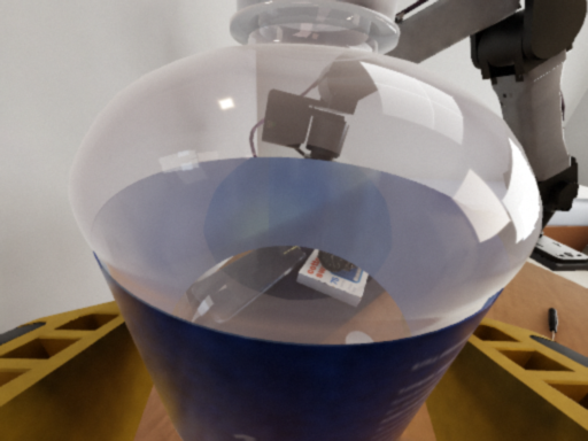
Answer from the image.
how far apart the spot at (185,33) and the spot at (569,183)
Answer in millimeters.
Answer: 641 mm
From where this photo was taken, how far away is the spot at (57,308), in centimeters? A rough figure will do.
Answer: 12 cm
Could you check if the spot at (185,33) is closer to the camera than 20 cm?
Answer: Nope
